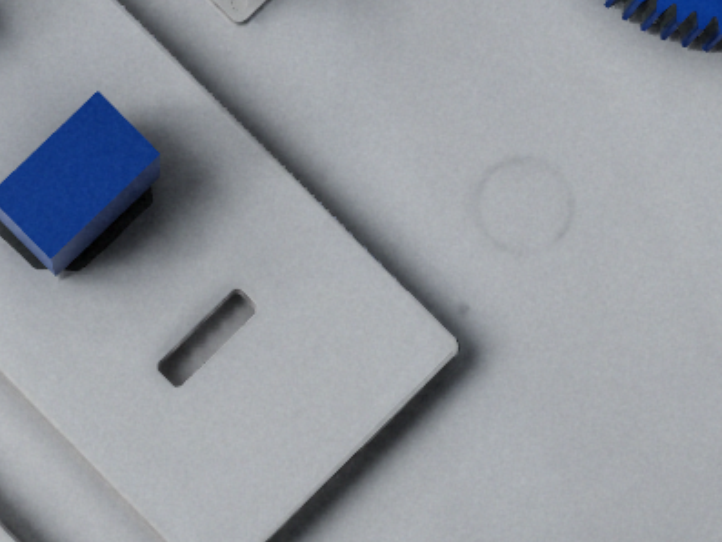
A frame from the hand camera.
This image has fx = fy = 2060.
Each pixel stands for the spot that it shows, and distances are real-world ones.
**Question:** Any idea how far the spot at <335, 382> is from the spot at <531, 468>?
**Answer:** 33 mm.

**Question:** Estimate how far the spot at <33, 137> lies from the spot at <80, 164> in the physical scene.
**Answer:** 20 mm.

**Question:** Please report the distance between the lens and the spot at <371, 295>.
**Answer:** 297 mm.

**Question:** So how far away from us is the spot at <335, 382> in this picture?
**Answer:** 295 mm.

